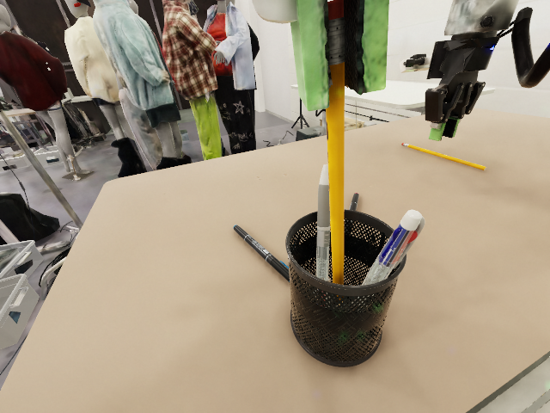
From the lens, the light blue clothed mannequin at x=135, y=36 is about 154 cm away.
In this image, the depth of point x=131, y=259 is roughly 31 cm.
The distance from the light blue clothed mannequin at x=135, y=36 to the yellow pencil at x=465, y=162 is 199 cm.
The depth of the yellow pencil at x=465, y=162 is 47 cm.
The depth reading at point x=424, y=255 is 28 cm.
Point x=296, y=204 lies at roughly 39 cm from the camera.
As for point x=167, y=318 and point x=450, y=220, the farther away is point x=450, y=220.
